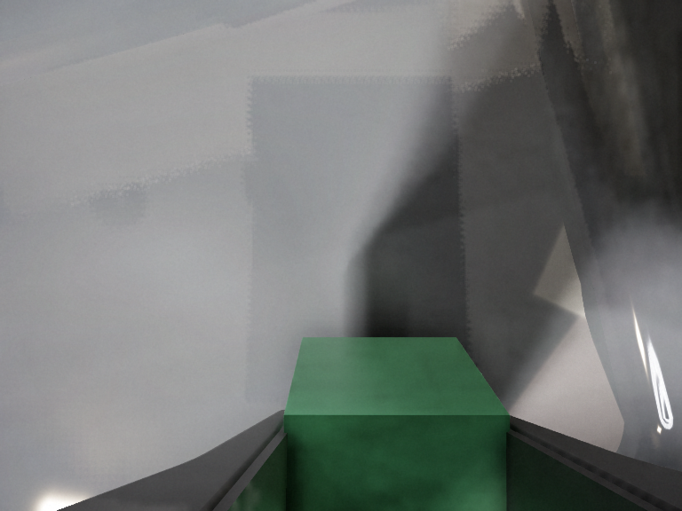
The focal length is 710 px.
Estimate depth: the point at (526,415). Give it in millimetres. about 137 mm
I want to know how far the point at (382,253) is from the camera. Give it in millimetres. about 133 mm
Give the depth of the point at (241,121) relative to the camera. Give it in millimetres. about 129 mm
